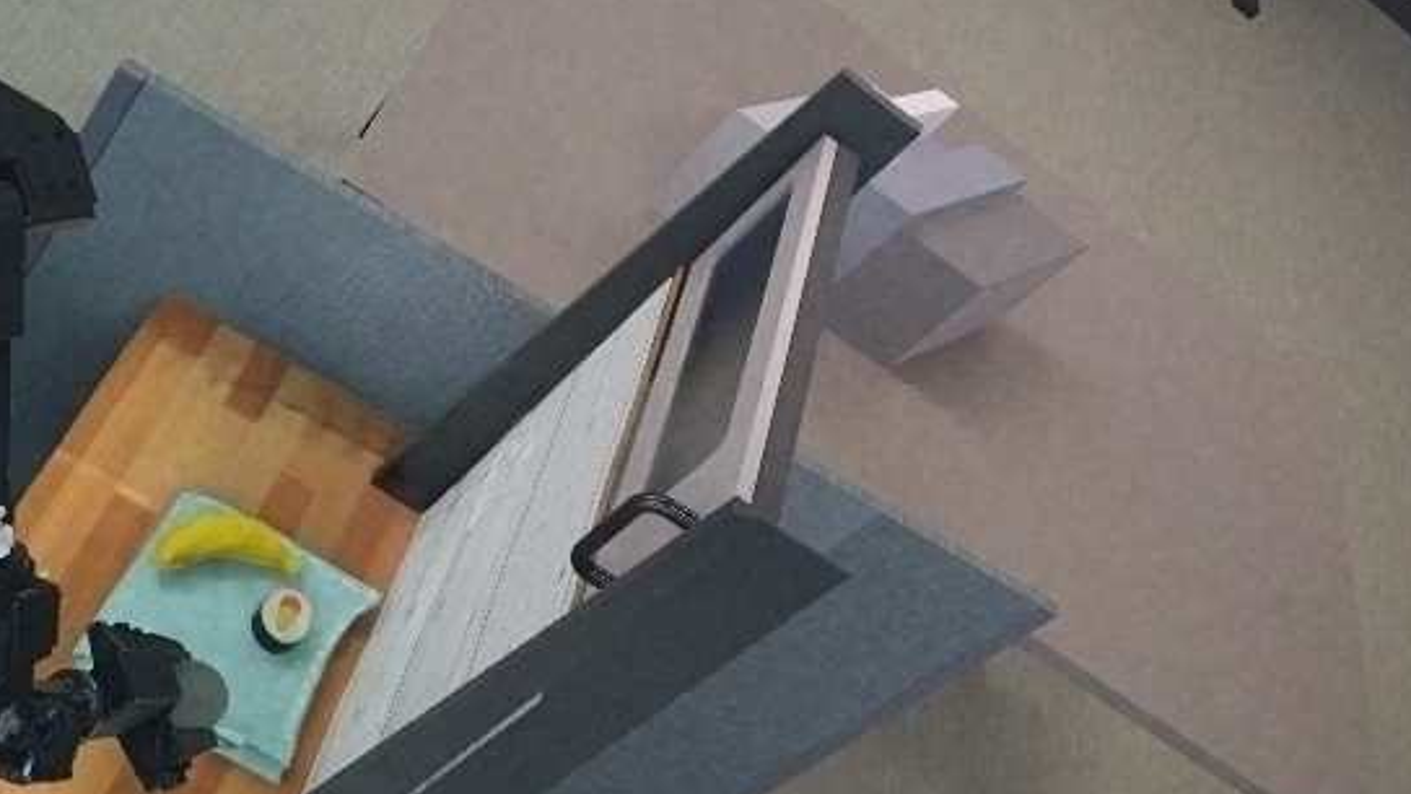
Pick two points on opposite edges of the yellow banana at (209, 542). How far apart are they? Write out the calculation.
Real size ~ 8.6 cm
Edge pixels: (161, 539), (287, 547)
Size in the image = sqrt((287 - 161)**2 + (547 - 539)**2) = 126 px
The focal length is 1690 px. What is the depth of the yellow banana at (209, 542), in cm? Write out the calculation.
Distance from the camera = focal length * real size / size in the image = 1690 * 8.6 / 126 = 115.3 cm
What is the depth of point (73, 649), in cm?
103.9
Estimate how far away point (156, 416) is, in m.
1.173
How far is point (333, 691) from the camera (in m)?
1.135
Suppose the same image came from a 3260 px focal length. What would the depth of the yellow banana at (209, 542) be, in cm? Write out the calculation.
Distance from the camera = focal length * real size / size in the image = 3260 * 8.6 / 126 = 222.5 cm
